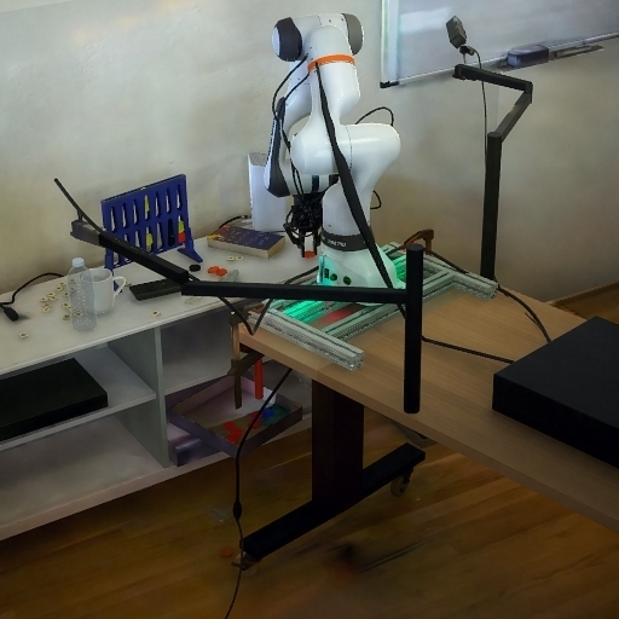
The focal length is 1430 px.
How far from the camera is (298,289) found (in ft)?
9.520

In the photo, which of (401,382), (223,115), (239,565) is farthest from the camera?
(223,115)

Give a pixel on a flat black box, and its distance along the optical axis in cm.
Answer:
(79,388), 371.8 cm

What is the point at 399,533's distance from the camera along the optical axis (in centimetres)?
383.7

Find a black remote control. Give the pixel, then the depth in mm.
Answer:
(157, 289), 3716 mm

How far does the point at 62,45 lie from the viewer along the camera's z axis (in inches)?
143.14

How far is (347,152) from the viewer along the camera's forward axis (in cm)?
325.0

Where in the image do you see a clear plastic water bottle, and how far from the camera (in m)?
[85, 318], 3.552 m

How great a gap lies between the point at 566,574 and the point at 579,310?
144.5 centimetres

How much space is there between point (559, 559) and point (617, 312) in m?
1.393

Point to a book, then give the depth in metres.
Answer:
[227,235], 3.989 metres

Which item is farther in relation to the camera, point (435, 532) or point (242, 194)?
point (242, 194)

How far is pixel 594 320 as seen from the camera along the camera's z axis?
3.166 meters

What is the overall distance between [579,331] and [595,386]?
232mm

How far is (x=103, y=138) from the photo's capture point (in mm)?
3808

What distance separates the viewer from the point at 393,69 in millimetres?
4180

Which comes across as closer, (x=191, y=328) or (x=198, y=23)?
(x=198, y=23)

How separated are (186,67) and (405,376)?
4.232 feet

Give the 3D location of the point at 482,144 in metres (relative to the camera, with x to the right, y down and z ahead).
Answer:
(0.544, -0.517, 4.489)

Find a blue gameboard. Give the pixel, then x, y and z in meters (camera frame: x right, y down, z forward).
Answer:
(166,189), at (-0.379, -0.318, 3.788)

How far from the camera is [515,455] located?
286.0 centimetres

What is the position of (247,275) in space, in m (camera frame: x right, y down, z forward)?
(-0.167, -0.092, 3.836)
